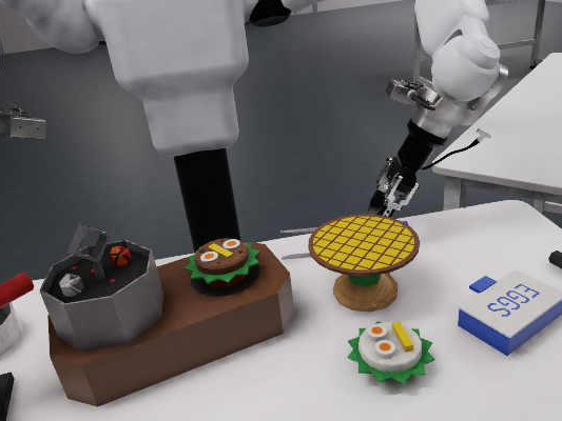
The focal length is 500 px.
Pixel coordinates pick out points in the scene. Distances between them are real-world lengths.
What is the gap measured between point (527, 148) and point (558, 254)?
1.591ft

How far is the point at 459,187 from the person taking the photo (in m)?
1.174

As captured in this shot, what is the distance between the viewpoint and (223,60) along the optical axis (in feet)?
3.457

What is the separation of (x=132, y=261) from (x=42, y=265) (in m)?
1.913

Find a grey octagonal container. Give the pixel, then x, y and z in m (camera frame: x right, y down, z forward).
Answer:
[92,321], at (-0.223, 0.132, 0.595)

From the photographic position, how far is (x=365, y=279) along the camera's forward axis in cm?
73.4

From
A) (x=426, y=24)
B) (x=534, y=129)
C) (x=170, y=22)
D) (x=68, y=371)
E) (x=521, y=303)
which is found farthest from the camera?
(x=534, y=129)

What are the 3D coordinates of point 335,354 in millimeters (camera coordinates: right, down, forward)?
(73, 191, 666)

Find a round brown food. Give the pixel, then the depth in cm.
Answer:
[229,252], 69.9 cm

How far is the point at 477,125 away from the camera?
134.9 cm

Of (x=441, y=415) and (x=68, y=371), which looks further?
(x=68, y=371)

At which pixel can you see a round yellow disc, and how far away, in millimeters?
[364, 255], 701 millimeters

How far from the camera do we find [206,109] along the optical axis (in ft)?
3.655

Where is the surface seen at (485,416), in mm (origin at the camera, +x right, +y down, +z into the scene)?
(228, 230, 558)

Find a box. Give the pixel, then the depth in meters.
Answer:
(489, 315), 0.650 meters

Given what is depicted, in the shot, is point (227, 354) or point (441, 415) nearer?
point (441, 415)

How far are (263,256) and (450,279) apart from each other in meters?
0.294

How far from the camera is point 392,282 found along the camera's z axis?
30.32 inches

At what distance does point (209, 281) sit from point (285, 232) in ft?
1.003

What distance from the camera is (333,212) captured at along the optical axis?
2503mm

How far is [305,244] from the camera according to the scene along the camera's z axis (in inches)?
35.95
